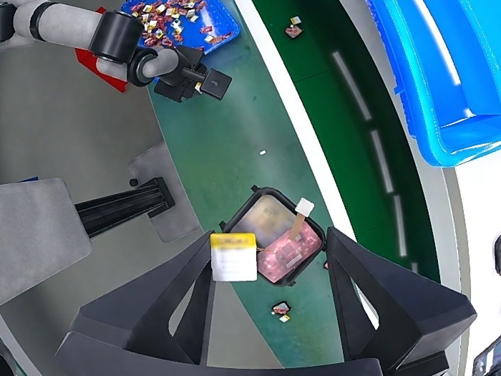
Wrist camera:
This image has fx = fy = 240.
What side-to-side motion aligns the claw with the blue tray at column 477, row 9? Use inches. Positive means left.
-7.4
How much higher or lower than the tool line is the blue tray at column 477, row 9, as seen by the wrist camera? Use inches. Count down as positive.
-6.1
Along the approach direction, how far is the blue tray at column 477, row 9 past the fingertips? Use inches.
3.3
